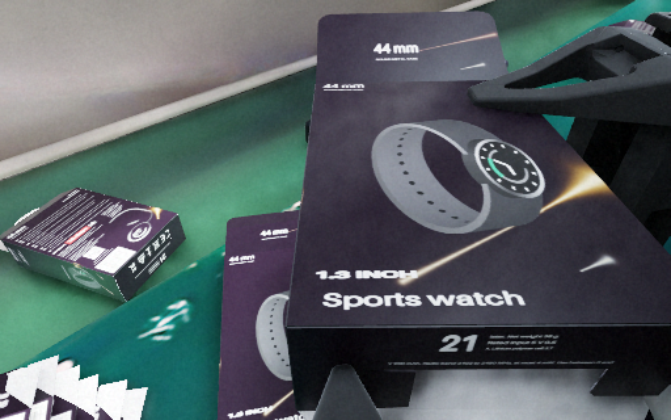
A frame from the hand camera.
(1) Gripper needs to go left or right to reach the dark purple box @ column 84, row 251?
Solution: Left
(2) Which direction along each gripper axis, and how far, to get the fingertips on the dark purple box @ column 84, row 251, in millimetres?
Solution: 253 millimetres left, 115 millimetres down, 298 millimetres forward
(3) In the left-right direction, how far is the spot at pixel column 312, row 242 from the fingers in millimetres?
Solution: 8 millimetres left
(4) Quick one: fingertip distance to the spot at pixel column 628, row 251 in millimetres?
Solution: About 84 millimetres
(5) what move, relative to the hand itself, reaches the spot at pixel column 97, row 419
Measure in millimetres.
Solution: 159 millimetres left, 153 millimetres down, 126 millimetres forward
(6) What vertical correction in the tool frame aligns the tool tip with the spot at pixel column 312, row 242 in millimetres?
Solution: 29 millimetres up
